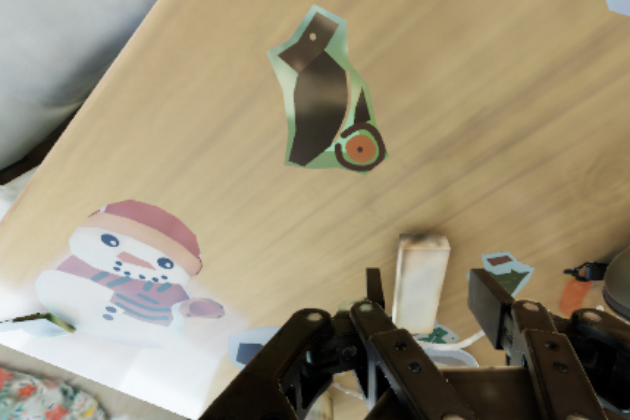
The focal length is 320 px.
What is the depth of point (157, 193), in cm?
16.8
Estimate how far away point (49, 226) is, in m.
0.180
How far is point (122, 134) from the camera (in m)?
0.150
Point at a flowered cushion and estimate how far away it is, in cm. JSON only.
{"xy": [56, 408], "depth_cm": 92.0}
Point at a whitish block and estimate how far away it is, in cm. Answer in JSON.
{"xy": [411, 291], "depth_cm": 19.3}
